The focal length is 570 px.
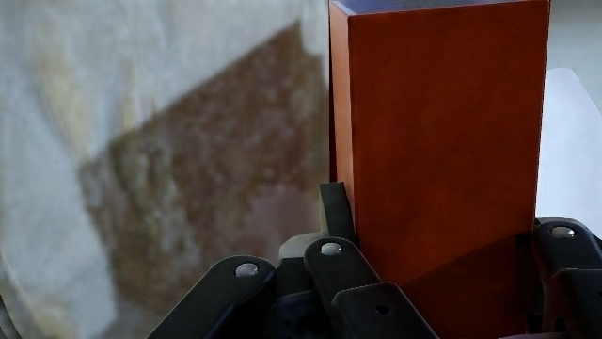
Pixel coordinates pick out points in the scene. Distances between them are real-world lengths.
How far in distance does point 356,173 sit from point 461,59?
3.3cm

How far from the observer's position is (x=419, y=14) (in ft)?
0.388

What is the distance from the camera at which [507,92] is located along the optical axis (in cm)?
12.3

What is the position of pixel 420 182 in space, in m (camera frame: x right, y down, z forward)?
(0.027, 0.003, 0.129)

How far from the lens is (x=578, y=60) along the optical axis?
5.310 ft

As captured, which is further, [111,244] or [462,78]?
[111,244]

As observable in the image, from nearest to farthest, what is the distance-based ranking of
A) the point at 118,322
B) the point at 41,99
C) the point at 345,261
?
the point at 345,261, the point at 41,99, the point at 118,322

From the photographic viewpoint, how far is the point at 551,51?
1.712m

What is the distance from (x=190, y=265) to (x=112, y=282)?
0.034 m

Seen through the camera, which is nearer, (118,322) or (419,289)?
(419,289)

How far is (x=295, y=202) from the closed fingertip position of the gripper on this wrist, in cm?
7.7

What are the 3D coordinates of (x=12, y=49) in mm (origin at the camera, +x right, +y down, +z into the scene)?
(-66, -27, 131)

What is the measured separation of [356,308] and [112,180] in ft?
0.305

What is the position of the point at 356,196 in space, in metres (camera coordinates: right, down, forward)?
(0.013, 0.006, 0.131)

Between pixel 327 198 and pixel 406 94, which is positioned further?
pixel 327 198

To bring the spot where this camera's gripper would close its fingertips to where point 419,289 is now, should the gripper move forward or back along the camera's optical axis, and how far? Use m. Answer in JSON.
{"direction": "back", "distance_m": 0.034}

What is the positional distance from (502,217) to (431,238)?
0.055 feet

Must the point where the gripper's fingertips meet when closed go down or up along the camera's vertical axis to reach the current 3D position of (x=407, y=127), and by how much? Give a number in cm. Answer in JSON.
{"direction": "up", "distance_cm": 2.0}

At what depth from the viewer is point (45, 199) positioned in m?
0.140

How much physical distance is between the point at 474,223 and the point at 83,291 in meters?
0.100

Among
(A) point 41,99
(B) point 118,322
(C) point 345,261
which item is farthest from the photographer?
(B) point 118,322

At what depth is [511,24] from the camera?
0.389ft

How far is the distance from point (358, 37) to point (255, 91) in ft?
0.317

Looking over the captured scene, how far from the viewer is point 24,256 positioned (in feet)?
0.448

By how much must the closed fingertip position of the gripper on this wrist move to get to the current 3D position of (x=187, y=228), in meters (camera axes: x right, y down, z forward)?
(-0.068, 0.008, 0.014)

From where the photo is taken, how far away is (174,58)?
17.3 centimetres

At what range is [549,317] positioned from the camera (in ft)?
0.350
